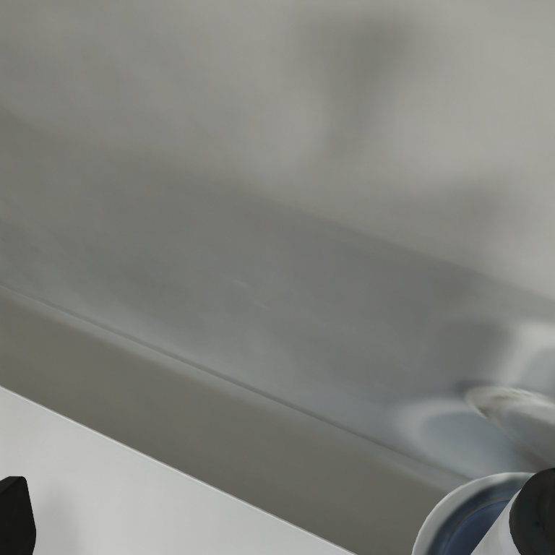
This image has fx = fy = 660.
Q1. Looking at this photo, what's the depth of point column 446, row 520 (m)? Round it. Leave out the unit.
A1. 0.35

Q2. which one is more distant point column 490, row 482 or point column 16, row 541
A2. point column 490, row 482

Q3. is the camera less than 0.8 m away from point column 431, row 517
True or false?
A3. true

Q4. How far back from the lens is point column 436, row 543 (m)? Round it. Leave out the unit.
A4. 0.34

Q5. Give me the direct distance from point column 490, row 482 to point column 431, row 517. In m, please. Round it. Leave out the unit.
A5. 0.04

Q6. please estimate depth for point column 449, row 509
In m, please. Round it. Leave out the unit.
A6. 0.35

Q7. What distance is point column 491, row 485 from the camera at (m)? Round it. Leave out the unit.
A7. 0.36

